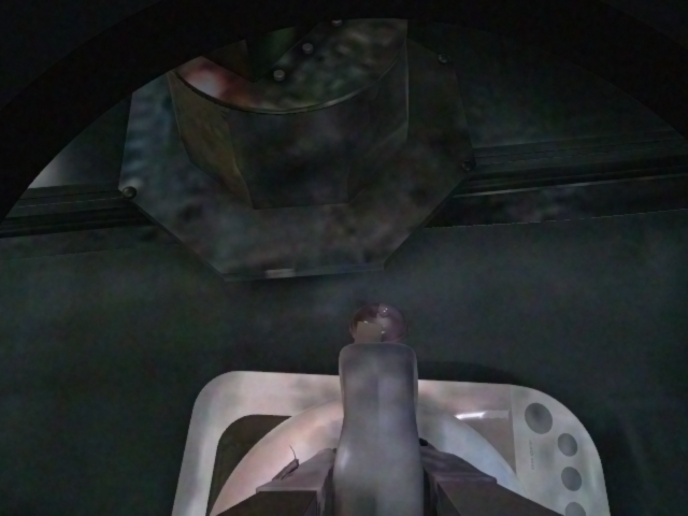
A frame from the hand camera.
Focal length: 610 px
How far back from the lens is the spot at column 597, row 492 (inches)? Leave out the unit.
10.1
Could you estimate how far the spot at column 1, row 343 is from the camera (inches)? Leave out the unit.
12.8
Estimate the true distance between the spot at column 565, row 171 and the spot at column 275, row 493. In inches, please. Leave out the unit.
11.7
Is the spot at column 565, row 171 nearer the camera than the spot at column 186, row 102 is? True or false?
false
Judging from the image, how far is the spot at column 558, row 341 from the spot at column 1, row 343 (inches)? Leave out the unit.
11.5
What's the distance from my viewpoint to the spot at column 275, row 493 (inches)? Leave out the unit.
4.7
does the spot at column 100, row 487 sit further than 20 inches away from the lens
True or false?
false
